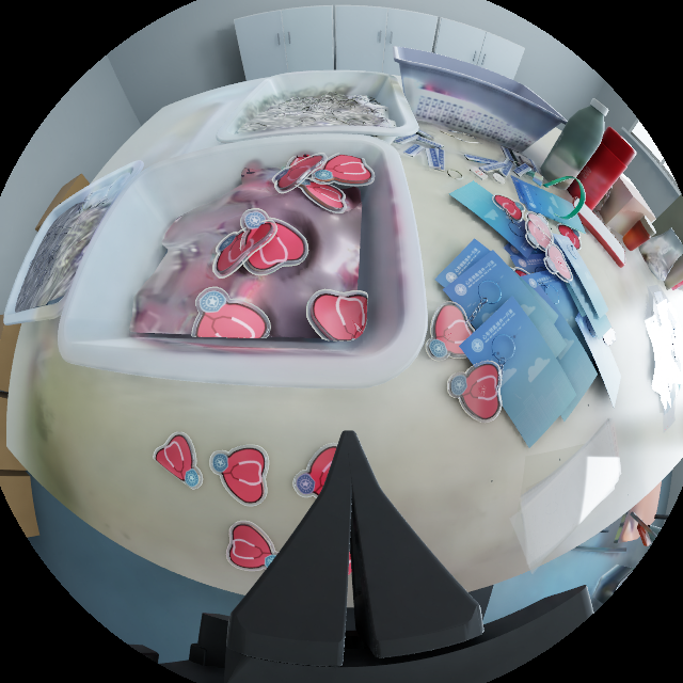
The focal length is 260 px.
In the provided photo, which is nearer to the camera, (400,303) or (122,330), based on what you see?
(400,303)

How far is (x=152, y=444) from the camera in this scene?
19.3 cm

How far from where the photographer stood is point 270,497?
0.184m

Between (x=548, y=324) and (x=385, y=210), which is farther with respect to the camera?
(x=548, y=324)

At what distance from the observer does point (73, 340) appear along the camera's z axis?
13.9 cm

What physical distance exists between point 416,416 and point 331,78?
59.7cm

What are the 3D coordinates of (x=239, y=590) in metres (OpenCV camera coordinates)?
(-0.099, 0.243, 0.150)

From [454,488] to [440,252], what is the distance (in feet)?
0.786

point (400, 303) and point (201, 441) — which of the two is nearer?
point (400, 303)

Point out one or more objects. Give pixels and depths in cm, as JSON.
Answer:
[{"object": "blue card", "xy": [482, 298], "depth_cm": 22.6}, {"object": "loose red heart", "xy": [350, 168], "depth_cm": 19.7}, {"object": "grey basket", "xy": [478, 105], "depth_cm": 27.9}]

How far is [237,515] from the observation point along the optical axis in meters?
0.177

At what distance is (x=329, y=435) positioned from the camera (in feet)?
0.661

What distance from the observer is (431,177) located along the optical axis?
30.0 cm

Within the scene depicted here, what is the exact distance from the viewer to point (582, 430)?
7.61 inches

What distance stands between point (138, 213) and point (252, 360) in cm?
26.7

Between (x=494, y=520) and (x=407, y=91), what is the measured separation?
647 millimetres

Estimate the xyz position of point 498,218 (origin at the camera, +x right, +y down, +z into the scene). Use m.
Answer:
(0.213, -0.167, 0.272)

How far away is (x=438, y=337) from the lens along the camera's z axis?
21.9 cm
